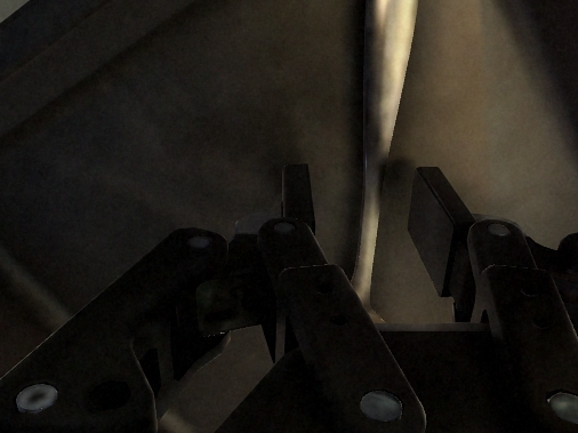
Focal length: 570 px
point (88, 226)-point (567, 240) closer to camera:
Point (567, 240).
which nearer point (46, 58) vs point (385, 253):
Point (46, 58).
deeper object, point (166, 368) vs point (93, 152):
Point (93, 152).
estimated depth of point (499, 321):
92 millimetres.
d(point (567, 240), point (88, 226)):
139 millimetres.
